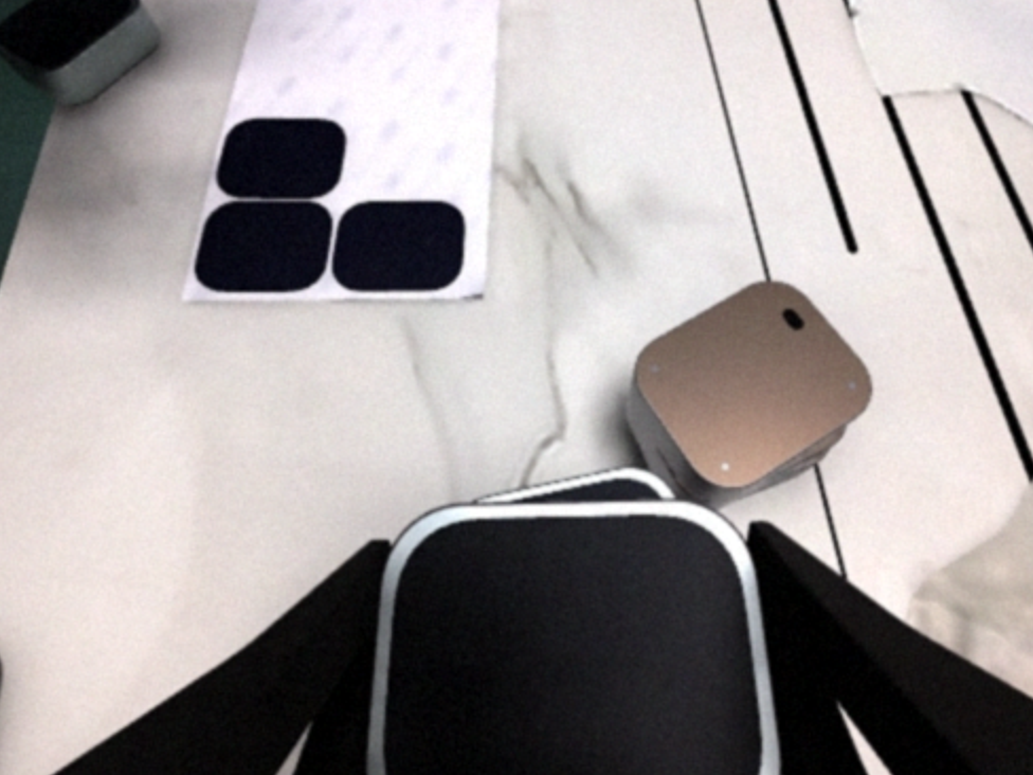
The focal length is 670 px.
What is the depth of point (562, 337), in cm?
25.3
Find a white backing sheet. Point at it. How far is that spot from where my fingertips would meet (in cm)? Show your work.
Where the fingertips would meet: pixel (567, 561), depth ≈ 11.0 cm
White backing sheet: pixel (420, 102), depth ≈ 30.0 cm
Ahead = object depth − fingertip depth = 30.0 − 11.0 = 19.0 cm
Right of the fingertips ≈ -6.3 cm
Down from the fingertips ≈ -14.0 cm
Total distance = √(ahead² + right² + down²) = √(19.0² + (-6.3)² + (-14.0)²) = 24.4 cm
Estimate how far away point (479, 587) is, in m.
0.100
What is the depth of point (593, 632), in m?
0.097
